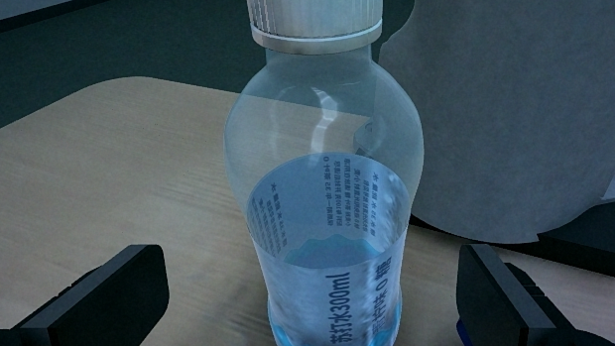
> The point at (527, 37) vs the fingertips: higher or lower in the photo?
higher
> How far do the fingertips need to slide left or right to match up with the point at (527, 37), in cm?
right by 8.4
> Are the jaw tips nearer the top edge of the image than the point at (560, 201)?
no
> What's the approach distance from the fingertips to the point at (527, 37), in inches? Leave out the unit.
2.3
